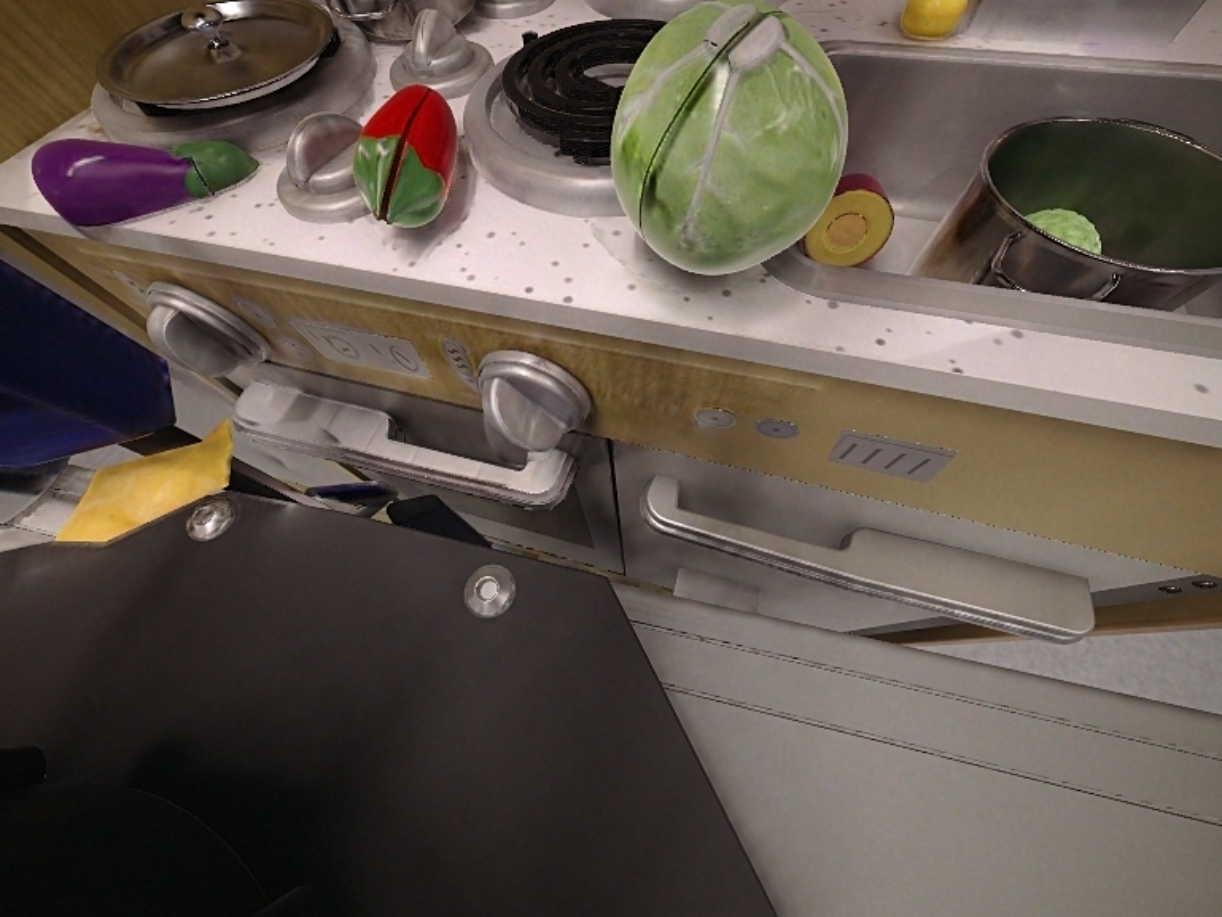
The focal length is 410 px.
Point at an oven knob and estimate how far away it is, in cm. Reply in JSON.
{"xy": [215, 338], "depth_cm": 23.2}
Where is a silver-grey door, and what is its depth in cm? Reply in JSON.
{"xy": [802, 554], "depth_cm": 22.9}
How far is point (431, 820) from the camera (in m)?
0.056
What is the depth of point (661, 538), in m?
0.371
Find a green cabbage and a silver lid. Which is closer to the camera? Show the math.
Green cabbage: at (669, 89), depth ≈ 9.5 cm
Silver lid: at (282, 32), depth ≈ 19.5 cm
Comparison: 9.5 < 19.5
Closer: green cabbage
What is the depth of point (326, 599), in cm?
7.0
